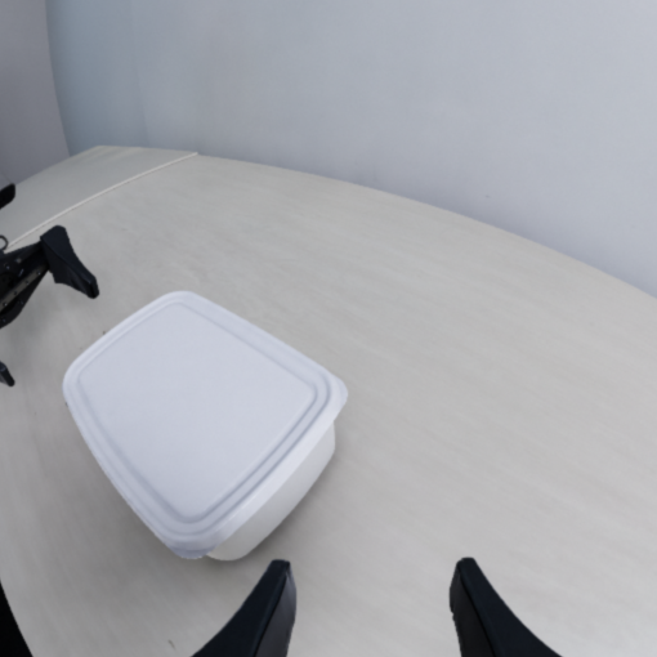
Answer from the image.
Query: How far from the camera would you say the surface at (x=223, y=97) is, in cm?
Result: 71.8
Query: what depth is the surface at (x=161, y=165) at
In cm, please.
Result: 85.7
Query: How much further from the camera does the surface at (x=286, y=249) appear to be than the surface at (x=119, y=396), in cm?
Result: 24.1
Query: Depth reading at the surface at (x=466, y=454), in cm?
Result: 22.0
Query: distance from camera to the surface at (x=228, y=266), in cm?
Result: 41.9
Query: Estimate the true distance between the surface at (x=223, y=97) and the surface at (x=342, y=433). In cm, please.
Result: 84.0
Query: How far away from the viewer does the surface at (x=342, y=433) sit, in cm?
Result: 24.2
